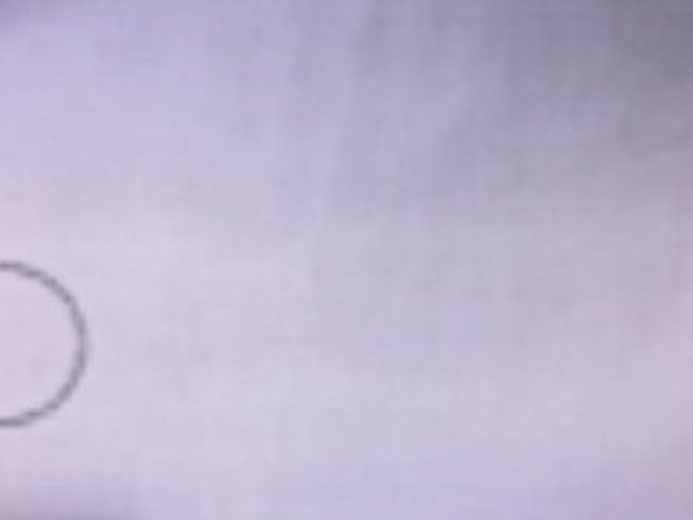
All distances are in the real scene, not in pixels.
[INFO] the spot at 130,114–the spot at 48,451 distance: 3.2 cm
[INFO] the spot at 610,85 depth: 16.3 cm
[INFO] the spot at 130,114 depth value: 15.9 cm
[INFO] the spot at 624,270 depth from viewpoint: 16.1 cm
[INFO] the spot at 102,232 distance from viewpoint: 15.8 cm
